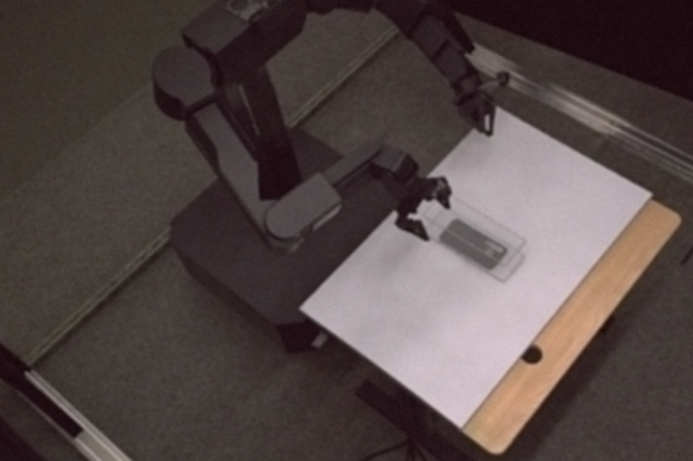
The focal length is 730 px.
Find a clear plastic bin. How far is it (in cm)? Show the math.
Position in the image: (487, 247)
Opposite edges: (461, 256), (486, 215)
Apparent size = sqrt((486 - 461)^2 + (256 - 215)^2) = 48 px
Real size ≈ 11.7 cm
Depth = focal length * real size / apparent size = 730 * 11.7 / 48 = 177.9 cm
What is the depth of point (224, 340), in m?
2.465
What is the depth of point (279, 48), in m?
1.635
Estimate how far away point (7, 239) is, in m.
2.732
